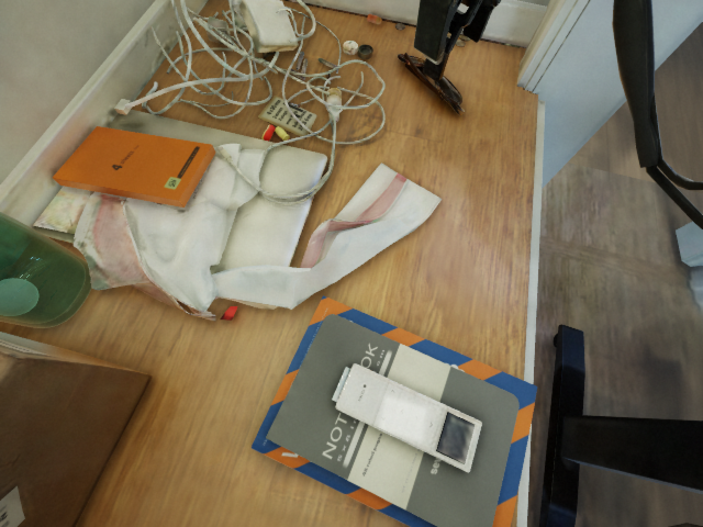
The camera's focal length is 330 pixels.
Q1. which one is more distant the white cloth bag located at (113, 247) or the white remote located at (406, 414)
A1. The white cloth bag lies farther out.

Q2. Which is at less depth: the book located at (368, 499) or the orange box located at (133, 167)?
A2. The book is closer to the camera.

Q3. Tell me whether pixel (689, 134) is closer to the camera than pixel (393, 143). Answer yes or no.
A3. No.

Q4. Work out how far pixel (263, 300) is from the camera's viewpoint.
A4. It's about 0.36 m away.

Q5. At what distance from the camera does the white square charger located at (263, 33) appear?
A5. Close to 0.51 m.

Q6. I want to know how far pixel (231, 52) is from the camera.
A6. I'd estimate 0.55 m.

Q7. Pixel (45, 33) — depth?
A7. Roughly 0.38 m.

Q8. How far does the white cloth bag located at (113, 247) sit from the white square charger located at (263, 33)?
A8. It's about 0.38 m.

